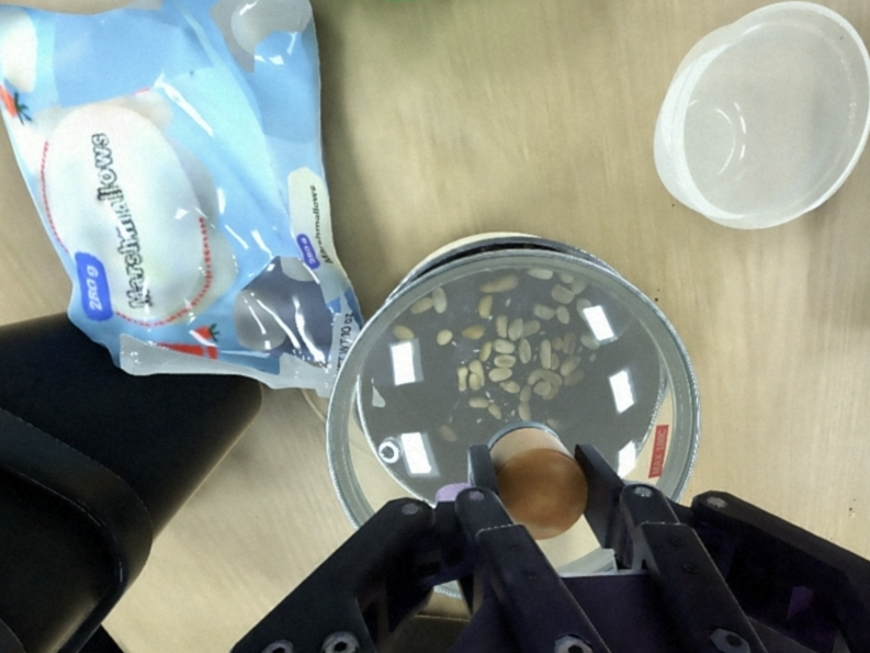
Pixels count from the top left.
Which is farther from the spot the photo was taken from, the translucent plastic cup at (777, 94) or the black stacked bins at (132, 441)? The translucent plastic cup
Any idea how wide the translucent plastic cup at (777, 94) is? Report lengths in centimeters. 9.5 cm
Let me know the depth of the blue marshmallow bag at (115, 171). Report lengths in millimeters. 189 mm
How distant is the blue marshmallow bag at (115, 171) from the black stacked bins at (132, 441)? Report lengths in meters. 0.117 m
